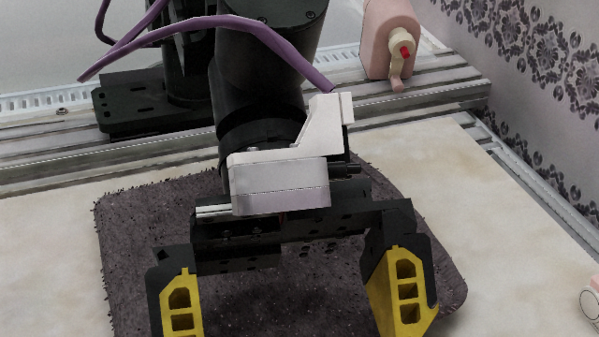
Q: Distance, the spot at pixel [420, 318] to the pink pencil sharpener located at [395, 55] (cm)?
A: 39.1
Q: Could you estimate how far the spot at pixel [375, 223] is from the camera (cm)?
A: 36.6
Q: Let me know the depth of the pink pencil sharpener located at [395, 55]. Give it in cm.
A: 68.7
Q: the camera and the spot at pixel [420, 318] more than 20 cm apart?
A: yes
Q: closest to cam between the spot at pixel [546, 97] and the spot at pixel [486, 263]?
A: spot at pixel [486, 263]
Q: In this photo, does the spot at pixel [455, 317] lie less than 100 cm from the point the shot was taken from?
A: yes
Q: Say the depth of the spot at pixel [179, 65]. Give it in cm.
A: 61.5
